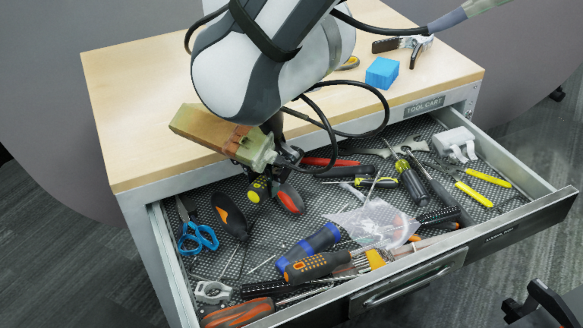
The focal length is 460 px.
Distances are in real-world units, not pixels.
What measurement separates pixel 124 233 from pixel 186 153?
3.814ft

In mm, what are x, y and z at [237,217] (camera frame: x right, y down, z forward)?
(-88, 87, 754)

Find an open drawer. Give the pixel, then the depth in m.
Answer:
(452, 253), 0.675 m

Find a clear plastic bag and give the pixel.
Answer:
(388, 217)

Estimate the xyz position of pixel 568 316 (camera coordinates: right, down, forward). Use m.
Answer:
(0.373, 0.205, 0.627)

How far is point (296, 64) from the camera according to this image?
1.377 ft

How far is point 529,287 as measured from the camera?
2.222ft

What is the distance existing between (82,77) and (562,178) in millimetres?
1807

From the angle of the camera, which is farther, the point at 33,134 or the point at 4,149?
the point at 4,149

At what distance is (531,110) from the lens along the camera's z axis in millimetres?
2232

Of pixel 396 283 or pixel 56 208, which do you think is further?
pixel 56 208

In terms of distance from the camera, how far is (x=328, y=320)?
643 mm

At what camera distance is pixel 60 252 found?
1.715 metres

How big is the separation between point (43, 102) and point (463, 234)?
1112 mm

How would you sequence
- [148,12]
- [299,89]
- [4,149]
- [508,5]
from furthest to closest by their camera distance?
[4,149] > [508,5] > [148,12] > [299,89]

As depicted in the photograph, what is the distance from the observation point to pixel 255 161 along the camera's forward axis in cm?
51.8

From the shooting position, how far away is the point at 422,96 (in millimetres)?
867

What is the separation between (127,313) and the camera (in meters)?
1.517

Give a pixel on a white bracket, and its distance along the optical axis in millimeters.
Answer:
[455,140], 876 millimeters

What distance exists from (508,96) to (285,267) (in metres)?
1.758
